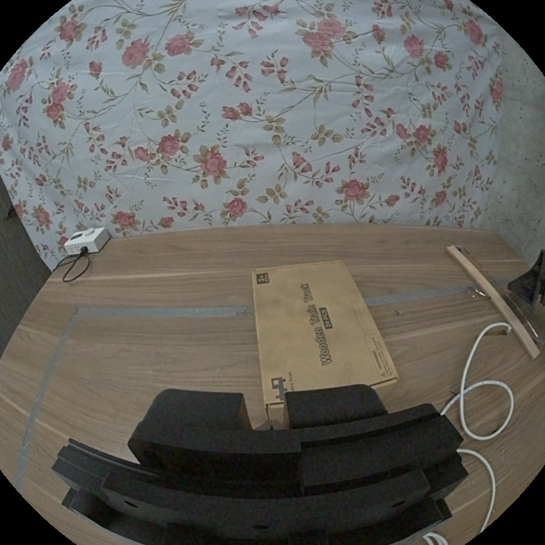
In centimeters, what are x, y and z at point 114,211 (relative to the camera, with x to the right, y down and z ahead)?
(-41.8, -16.0, 49.8)

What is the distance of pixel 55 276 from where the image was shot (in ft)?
1.433

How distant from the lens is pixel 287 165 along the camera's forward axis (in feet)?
1.547

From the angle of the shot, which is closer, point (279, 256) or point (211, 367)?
point (211, 367)

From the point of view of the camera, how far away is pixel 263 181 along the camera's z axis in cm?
49.2

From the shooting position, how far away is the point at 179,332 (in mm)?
330

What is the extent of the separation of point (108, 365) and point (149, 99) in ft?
1.632

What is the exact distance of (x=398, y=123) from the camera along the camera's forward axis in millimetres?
409

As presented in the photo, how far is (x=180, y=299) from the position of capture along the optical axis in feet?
1.253

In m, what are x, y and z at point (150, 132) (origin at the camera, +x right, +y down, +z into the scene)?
(-0.257, -0.295, 0.378)

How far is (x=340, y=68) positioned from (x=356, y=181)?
273mm

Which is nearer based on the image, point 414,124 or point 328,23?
point 328,23

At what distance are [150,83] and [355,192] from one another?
53.0 cm

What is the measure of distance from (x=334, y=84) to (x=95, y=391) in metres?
0.692

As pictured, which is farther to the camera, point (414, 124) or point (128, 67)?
point (414, 124)

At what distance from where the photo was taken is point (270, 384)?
0.208m

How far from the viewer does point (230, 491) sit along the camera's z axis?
2.6 centimetres
